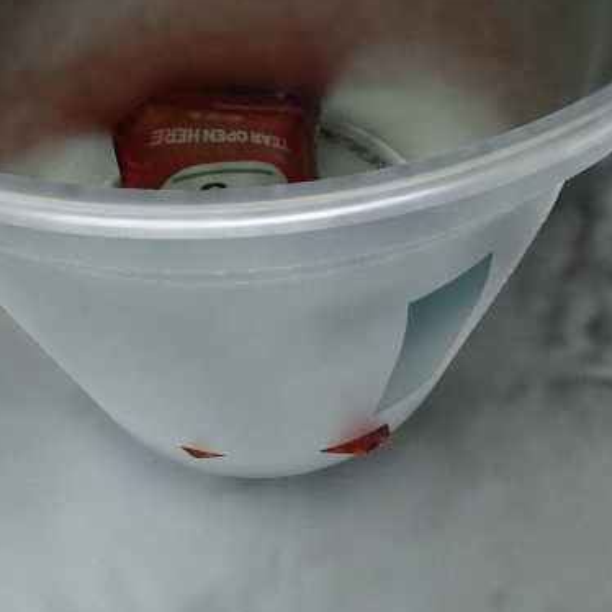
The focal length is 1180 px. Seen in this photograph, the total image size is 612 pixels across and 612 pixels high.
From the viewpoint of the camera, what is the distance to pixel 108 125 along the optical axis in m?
0.192

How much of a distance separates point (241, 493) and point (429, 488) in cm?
2.9

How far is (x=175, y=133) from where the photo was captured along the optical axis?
192 mm

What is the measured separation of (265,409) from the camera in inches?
5.20

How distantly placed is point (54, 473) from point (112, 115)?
0.057 meters

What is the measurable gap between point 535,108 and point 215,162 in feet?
0.193

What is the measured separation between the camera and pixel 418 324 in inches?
4.60

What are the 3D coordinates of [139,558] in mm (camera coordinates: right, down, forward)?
(-25, 38, 181)

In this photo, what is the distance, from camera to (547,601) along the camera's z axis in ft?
0.585

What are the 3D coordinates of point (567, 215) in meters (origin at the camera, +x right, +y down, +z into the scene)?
(0.045, -0.016, 0.202)

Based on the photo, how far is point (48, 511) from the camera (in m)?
0.183

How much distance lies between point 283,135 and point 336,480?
5.8 centimetres

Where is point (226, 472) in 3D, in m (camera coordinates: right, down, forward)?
(-0.012, 0.025, 0.179)

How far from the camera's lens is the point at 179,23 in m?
0.183

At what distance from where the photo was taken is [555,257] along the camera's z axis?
19.9 centimetres

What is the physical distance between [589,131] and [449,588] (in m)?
0.125

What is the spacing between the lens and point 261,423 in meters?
0.139
